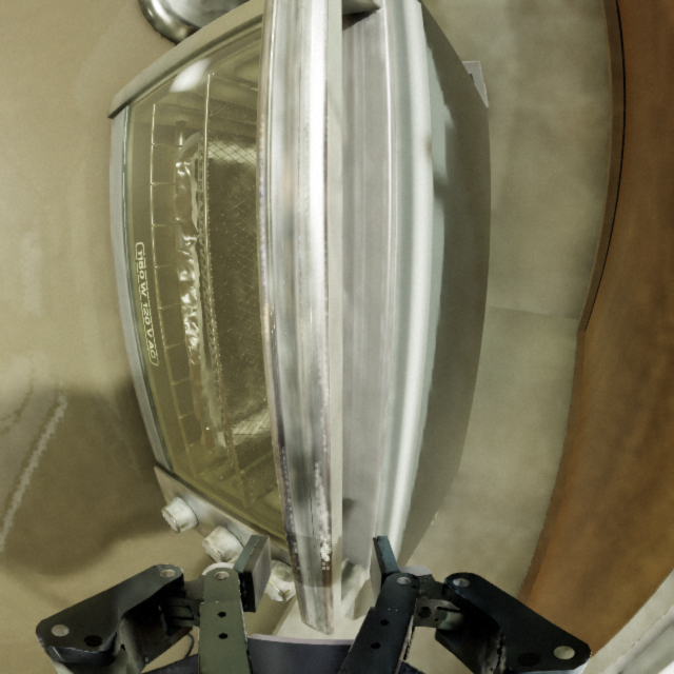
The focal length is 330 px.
Q: Estimate the distance from the camera to the silver toaster oven seen at column 297, row 174. In meters, please. Reply in plain English.
A: Around 0.076 meters.
Q: Tell me if pixel column 139, row 550 is farther away than pixel column 305, row 48. (yes/no)
A: Yes
Q: From the camera, how far is pixel column 189, row 651 (meters)? Reply in plain English.
A: I'd say 0.367 meters.
Q: For this image, is pixel column 91, row 347 less than 0.5 meters away from the camera? (yes/no)
A: Yes
Q: From where this photo was taken, how far away is pixel column 659, row 467 (meters)? Reply in plain English.
A: Roughly 0.135 meters from the viewpoint.
Q: hey which is further back, pixel column 338, row 566 or pixel column 174, row 25
Reply in plain English.
A: pixel column 174, row 25
